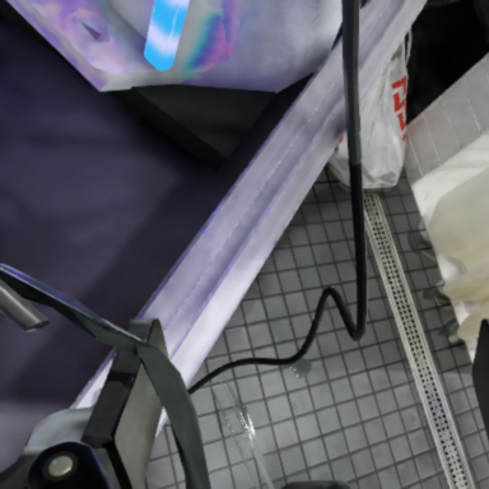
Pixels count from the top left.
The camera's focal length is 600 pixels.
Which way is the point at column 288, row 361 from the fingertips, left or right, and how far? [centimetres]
Looks like 3.1 centimeters to the left.

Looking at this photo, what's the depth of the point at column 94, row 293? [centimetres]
It's 22.3 centimeters away.

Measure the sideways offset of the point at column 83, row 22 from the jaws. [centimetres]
Approximately 9.2 centimeters to the left.

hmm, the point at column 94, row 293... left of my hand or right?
My answer: left.

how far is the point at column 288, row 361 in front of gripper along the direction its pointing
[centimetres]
Approx. 24.5 centimeters.

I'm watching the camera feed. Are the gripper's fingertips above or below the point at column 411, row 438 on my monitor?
The gripper's fingertips appear above the point at column 411, row 438 in the image.

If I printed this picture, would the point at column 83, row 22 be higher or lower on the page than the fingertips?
In the picture, the point at column 83, row 22 appears higher than the fingertips.

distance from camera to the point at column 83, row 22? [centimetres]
About 23.2 centimeters from the camera.

